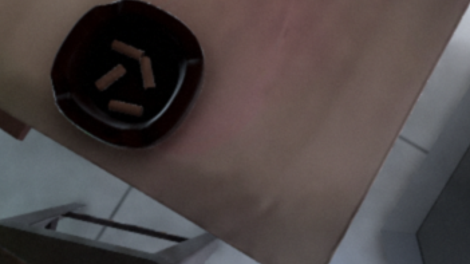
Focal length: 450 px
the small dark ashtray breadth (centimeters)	10.4
